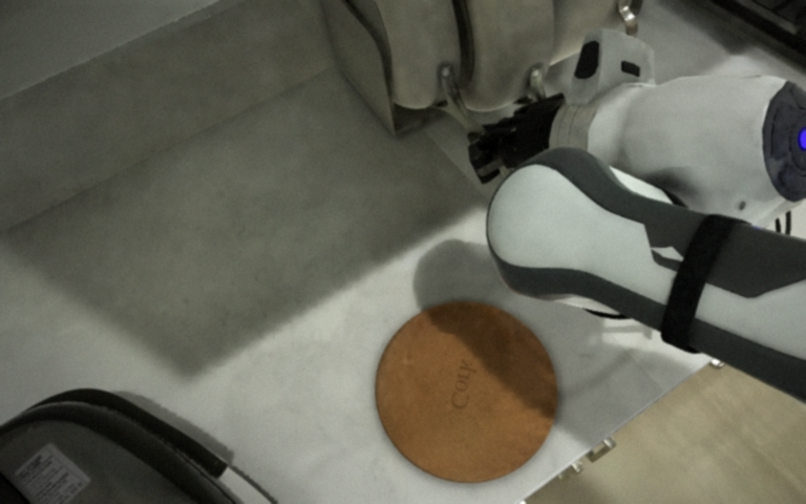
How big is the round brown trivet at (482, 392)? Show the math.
Actual span ≈ 18.4 cm
Edge pixels: (374, 392), (557, 392)
Span in pixels = 557 − 374 = 183 px
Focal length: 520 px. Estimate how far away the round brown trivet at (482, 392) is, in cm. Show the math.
Distance from the camera = focal length × actual span ÷ span in pixels = 520 × 18.4 ÷ 183 = 52.3 cm
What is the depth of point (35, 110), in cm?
62.0
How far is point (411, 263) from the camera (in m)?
0.616
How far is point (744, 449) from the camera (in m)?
1.316
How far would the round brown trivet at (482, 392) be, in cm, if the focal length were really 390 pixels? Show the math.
Distance from the camera = focal length × actual span ÷ span in pixels = 390 × 18.4 ÷ 183 = 39.2 cm
